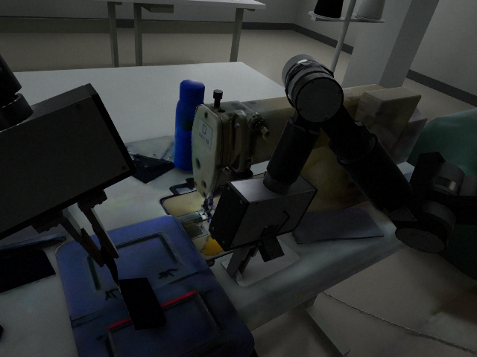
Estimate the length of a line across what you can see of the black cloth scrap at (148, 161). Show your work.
Actual span ≈ 8.2 cm
Edges: (134, 159), (170, 165)
Apparent span = sqrt((170 - 134)^2 + (165 - 159)^2) = 36 px
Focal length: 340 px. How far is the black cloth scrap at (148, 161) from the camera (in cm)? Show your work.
Depth = focal length * actual span / apparent span = 340 * 8.2 / 36 = 77.4 cm
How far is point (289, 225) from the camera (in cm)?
50.3
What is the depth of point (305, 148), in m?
0.400
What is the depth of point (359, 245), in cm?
64.0
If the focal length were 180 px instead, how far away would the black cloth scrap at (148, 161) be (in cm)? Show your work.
Depth = focal length * actual span / apparent span = 180 * 8.2 / 36 = 41.0 cm
